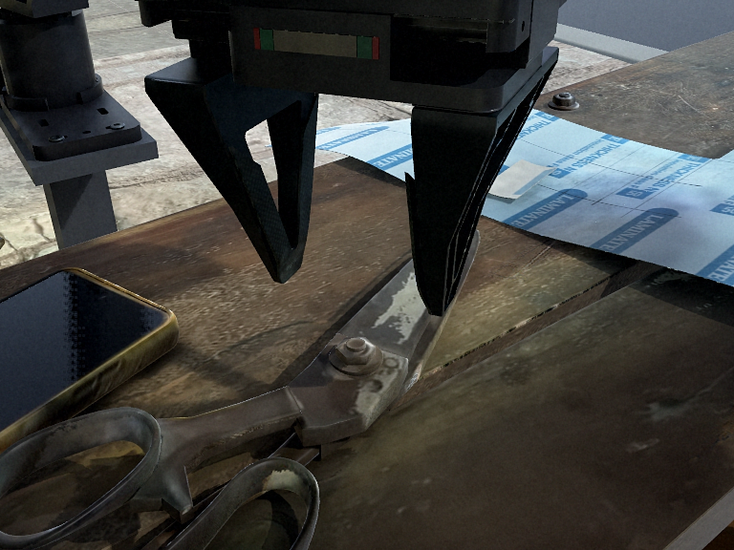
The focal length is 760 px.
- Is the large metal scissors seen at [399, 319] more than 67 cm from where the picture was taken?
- No
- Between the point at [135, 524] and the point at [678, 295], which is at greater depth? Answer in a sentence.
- That would be the point at [678, 295].
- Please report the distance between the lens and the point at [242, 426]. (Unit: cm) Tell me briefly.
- 23.8 cm from the camera.
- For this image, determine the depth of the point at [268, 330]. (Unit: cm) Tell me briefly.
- Estimated at 31.8 cm.
